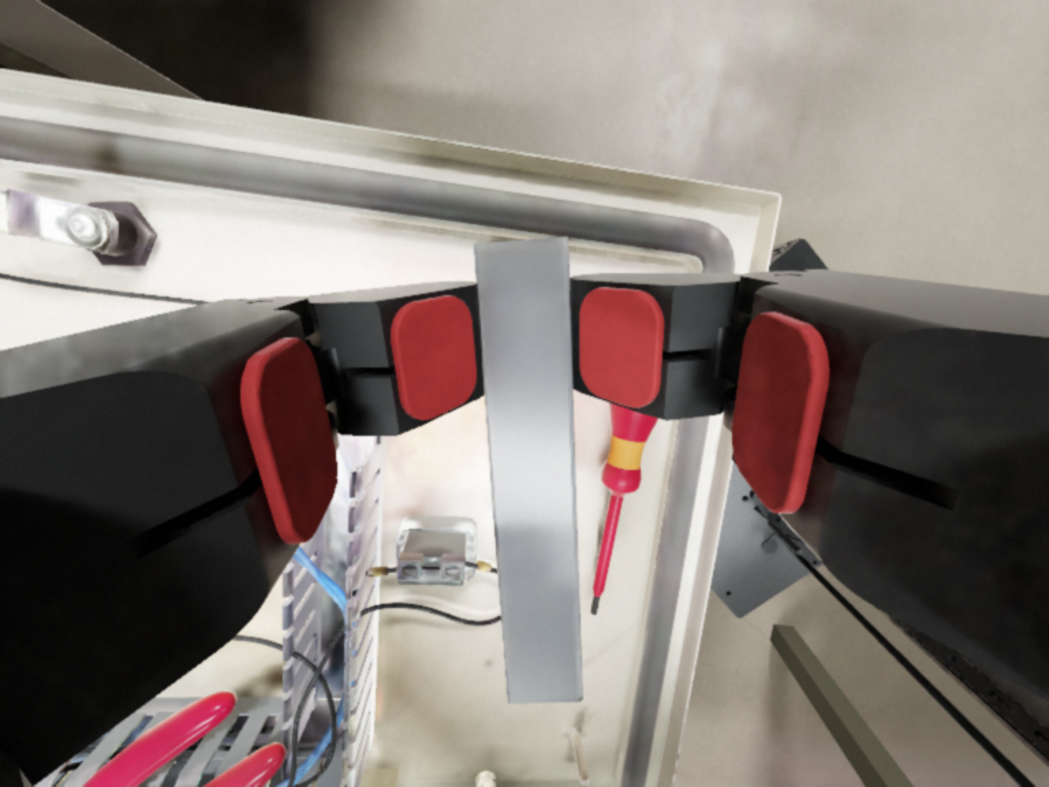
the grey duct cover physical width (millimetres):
30
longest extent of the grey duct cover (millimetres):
178
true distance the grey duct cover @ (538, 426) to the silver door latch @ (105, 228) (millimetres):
191
